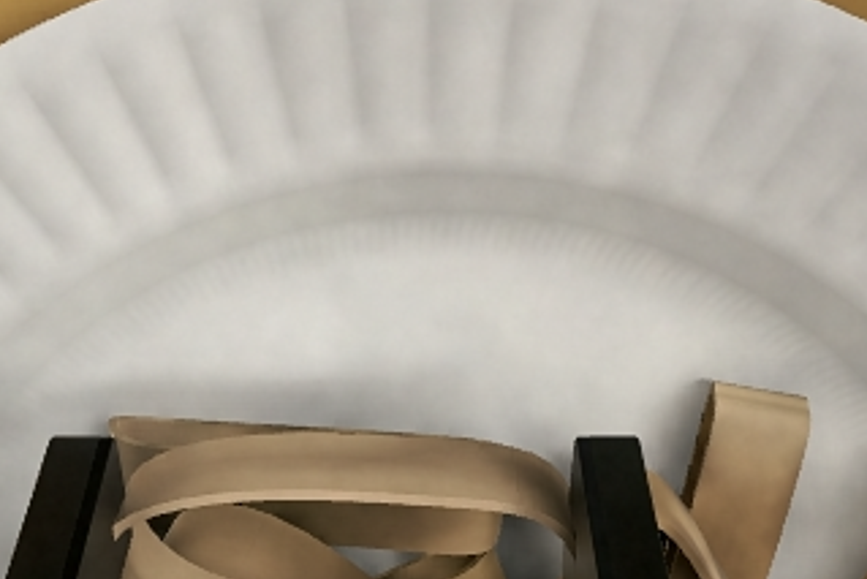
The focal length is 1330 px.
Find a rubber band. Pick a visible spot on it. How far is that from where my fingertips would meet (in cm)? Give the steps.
Where the fingertips would meet: pixel (350, 482), depth: about 15.0 cm
Rubber band: pixel (735, 517), depth: about 17.8 cm
Forward = object depth - fingertip depth = 17.8 - 15.0 = 2.8 cm
Right of the fingertips: about 5.0 cm
Down from the fingertips: about 0.8 cm
Straight-line distance = sqrt(forward^2 + right^2 + down^2) = sqrt(2.8^2 + 5.0^2 + 0.8^2) = 5.8 cm
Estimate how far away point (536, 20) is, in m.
0.15
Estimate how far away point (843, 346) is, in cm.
17.5
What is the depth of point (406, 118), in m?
0.16
